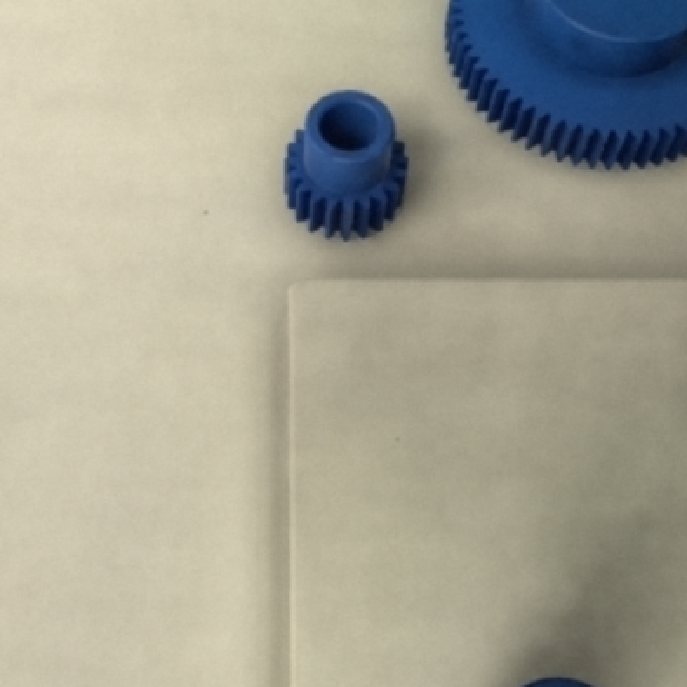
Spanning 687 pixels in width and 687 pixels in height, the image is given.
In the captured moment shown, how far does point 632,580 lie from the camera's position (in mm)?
179

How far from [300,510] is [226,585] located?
2.0 centimetres

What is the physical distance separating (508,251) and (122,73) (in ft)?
0.278

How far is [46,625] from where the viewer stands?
7.26 inches

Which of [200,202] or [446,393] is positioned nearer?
[446,393]

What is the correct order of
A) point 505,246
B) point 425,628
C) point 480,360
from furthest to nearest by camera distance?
point 505,246 > point 480,360 > point 425,628

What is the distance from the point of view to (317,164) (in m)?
0.207

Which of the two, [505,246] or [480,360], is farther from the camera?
[505,246]

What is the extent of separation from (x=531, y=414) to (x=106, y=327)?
76mm

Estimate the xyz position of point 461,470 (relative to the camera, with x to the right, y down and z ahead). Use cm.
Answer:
(1.8, 2.0, 18.5)

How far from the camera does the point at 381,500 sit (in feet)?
0.599

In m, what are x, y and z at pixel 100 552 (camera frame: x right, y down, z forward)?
(-0.040, 0.034, 0.190)

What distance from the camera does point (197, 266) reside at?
0.706ft

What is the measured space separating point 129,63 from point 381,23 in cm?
5.2

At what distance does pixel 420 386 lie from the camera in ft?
0.628

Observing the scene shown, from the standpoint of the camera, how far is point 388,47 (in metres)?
0.240

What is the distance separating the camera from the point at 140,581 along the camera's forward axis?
0.618 ft

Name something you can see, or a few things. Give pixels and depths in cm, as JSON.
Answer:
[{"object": "small blue gear", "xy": [334, 183], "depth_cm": 20.9}]
